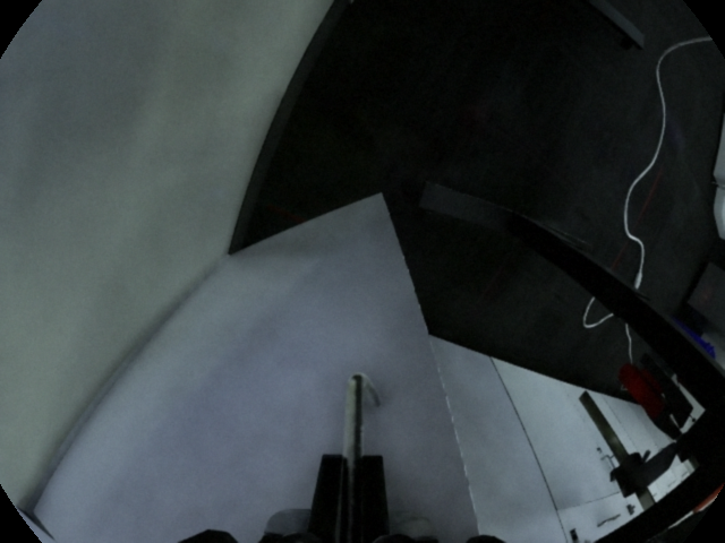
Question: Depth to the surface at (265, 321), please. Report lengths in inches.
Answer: 11.0 inches

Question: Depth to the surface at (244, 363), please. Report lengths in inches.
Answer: 8.7 inches

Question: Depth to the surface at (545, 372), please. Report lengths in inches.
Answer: 41.7 inches

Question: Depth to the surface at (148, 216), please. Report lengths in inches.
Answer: 11.4 inches

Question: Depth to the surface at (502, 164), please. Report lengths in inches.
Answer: 28.0 inches

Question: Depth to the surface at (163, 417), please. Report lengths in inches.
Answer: 7.3 inches

